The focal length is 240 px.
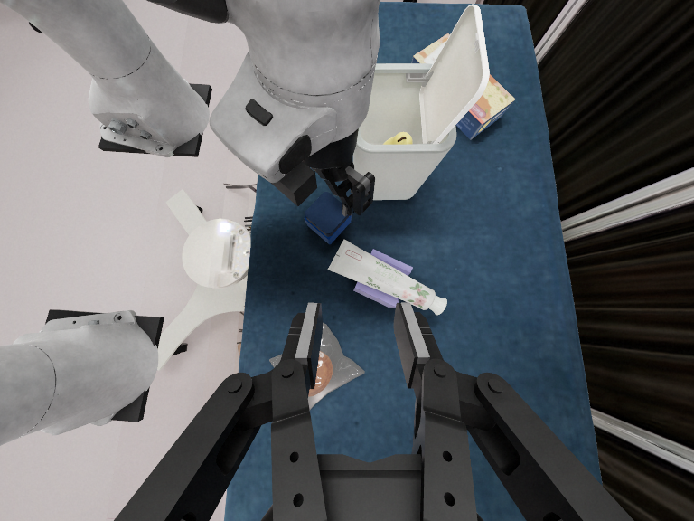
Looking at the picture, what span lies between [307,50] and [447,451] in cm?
18.7

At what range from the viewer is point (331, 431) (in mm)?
409

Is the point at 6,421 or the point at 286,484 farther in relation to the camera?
the point at 6,421

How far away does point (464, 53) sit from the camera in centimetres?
28.2

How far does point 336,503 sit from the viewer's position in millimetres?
62

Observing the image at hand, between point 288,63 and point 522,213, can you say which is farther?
point 522,213

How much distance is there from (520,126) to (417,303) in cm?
46.8

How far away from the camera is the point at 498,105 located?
0.479 m

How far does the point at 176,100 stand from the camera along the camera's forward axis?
0.447 metres

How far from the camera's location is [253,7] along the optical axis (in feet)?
0.386

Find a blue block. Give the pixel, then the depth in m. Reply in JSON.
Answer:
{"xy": [333, 223], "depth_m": 0.420}

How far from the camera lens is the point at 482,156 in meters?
0.509

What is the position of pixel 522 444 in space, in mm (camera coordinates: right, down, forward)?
(53, 56, 73)

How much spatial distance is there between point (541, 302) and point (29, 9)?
0.837m

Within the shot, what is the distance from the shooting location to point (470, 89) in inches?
10.66

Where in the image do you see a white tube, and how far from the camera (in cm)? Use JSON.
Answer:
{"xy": [389, 279], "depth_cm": 38.1}

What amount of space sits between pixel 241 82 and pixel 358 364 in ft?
1.361

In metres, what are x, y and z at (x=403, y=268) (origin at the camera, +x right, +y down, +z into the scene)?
(0.092, 0.012, 0.391)

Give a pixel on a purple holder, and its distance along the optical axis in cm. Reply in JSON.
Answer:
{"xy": [368, 292], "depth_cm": 38.3}

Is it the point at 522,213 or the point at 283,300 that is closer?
the point at 283,300
